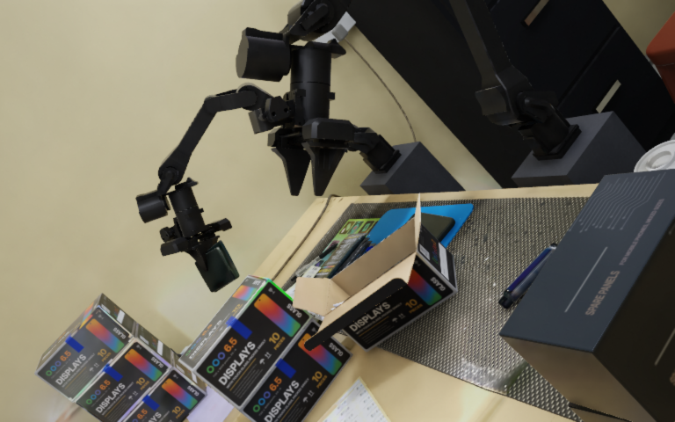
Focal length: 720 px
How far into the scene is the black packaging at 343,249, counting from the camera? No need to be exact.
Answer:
1.4 m
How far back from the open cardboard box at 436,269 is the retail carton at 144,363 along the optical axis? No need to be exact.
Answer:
0.4 m
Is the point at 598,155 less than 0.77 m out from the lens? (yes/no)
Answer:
no
